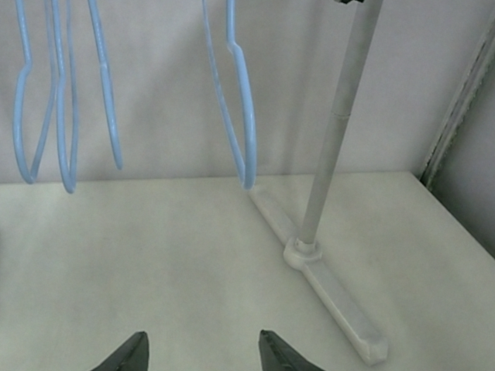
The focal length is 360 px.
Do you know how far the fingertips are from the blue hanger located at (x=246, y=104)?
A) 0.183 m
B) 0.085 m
B)
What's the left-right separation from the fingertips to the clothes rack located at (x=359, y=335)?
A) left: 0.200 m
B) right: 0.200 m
B)
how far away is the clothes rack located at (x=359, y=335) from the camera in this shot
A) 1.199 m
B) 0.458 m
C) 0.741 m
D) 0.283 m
B)
